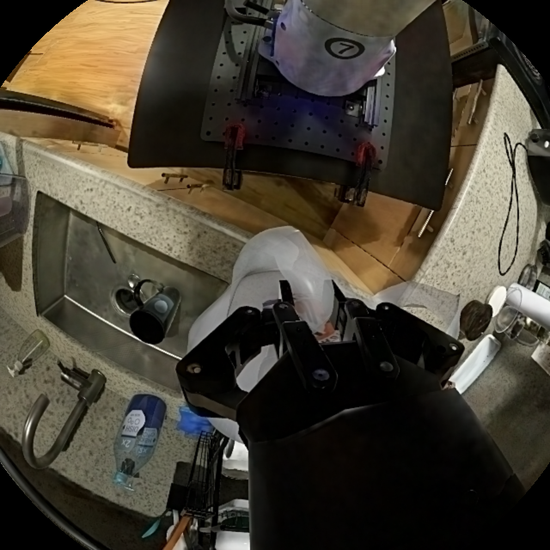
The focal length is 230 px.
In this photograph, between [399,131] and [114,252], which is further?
[114,252]

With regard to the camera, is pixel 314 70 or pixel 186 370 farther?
pixel 314 70

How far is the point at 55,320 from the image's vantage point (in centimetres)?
45.9

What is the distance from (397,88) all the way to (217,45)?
0.325 meters

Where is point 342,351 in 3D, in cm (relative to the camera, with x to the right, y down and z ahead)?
(2.9, 3.3, 9.3)

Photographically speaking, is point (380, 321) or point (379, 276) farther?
point (379, 276)

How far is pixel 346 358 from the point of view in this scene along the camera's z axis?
3.45 inches

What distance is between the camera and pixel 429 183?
0.343m

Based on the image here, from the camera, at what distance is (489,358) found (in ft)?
1.795

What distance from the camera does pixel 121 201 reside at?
1.075 feet

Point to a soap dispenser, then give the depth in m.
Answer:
(33, 342), 0.378 m

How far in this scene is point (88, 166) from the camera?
0.298 metres

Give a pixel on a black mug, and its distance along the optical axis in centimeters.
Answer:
[151,326], 47.6 centimeters

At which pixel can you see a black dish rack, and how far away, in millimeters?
(180,501), 288 millimeters

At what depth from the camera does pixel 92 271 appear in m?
0.529

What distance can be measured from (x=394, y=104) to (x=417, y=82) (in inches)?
3.50

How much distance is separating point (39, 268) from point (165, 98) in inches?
21.69

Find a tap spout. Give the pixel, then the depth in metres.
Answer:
(68,430), 0.294 metres

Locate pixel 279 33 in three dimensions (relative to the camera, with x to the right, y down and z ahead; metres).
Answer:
(0.005, -0.274, 0.157)

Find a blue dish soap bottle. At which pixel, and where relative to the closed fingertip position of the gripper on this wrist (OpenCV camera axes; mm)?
(144, 431), offset (-337, 365, 225)

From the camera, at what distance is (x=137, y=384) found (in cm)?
49.6

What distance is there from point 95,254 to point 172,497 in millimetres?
647
